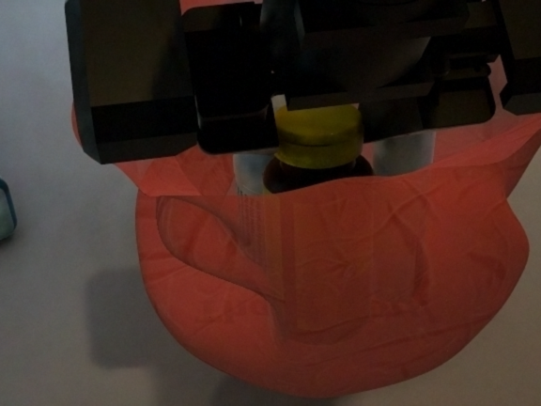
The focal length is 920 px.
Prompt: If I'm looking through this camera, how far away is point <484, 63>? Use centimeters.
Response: 34.0

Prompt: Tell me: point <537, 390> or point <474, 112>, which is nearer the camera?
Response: point <474, 112>

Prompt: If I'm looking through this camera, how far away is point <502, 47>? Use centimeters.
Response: 32.1

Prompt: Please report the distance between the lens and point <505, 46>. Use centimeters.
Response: 31.8

